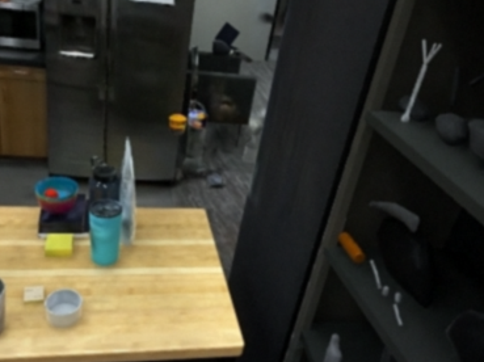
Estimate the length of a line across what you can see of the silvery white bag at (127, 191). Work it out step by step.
Actual size ≈ 32.9 cm
Edges: (127, 136), (127, 246)
Apparent size = 246 − 136 = 110 px
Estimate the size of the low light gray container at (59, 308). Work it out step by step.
Actual size ≈ 9.8 cm
Edges: (63, 288), (63, 327)
Apparent size = 327 − 288 = 39 px
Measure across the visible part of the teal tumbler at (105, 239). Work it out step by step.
Actual size ≈ 18.8 cm
Edges: (105, 199), (105, 266)
Apparent size = 266 − 199 = 67 px
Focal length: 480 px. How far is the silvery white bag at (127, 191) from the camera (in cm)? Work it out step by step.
Distance = focal length × actual size ÷ apparent size = 480 × 32.9 ÷ 110 = 143.6 cm
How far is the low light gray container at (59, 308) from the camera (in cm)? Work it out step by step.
Distance = focal length × actual size ÷ apparent size = 480 × 9.8 ÷ 39 = 120.6 cm
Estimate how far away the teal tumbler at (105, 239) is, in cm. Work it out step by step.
Distance = focal length × actual size ÷ apparent size = 480 × 18.8 ÷ 67 = 134.7 cm
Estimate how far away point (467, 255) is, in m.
1.434
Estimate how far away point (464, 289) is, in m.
1.294
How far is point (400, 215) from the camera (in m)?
1.188
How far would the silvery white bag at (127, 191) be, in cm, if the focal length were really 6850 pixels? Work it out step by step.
Distance = focal length × actual size ÷ apparent size = 6850 × 32.9 ÷ 110 = 2048.8 cm
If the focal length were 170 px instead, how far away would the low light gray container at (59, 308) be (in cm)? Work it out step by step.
Distance = focal length × actual size ÷ apparent size = 170 × 9.8 ÷ 39 = 42.7 cm
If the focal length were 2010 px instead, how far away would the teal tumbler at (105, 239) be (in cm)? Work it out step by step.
Distance = focal length × actual size ÷ apparent size = 2010 × 18.8 ÷ 67 = 564.0 cm
